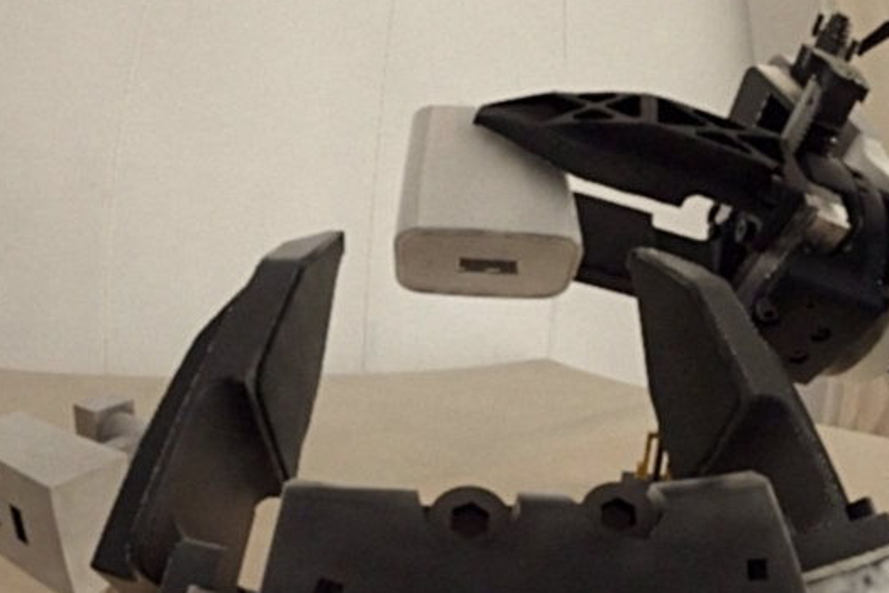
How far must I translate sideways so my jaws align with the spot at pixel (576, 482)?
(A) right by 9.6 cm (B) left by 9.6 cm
A
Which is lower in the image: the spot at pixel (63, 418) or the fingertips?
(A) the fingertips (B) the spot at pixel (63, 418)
B
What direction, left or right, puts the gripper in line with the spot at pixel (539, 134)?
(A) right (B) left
A
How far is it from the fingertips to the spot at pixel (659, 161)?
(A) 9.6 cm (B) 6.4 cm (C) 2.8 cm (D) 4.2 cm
D
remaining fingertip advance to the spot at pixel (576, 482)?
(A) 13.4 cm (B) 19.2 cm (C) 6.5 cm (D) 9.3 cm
A
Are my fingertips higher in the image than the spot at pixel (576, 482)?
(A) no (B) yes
B
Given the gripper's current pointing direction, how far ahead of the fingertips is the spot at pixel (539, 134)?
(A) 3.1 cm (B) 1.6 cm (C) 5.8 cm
B
